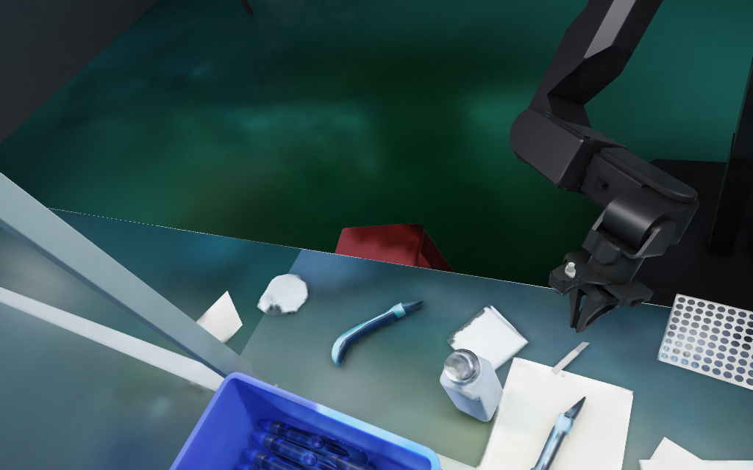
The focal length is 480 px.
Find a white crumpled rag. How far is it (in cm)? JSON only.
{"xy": [276, 304], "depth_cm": 100.0}
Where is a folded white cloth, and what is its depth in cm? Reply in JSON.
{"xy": [495, 344], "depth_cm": 78.7}
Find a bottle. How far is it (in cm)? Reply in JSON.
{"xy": [470, 399], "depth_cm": 65.6}
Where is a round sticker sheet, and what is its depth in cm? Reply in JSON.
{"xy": [723, 346], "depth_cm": 66.8}
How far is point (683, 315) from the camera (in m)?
0.71
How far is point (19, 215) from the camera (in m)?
0.50
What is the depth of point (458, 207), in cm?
203.6
